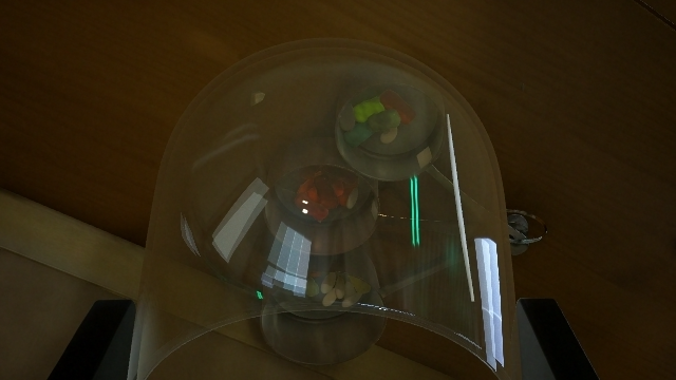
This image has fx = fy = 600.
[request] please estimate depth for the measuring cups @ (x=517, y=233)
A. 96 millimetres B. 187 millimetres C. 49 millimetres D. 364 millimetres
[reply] D
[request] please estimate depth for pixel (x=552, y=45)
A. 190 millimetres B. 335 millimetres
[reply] B
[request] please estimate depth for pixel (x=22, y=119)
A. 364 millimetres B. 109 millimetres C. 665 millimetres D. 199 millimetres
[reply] A
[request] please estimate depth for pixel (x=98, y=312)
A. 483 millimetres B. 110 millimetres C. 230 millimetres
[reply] B
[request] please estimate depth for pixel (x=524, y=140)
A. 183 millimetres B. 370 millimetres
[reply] B
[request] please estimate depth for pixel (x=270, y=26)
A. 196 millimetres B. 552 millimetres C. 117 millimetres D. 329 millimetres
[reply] D
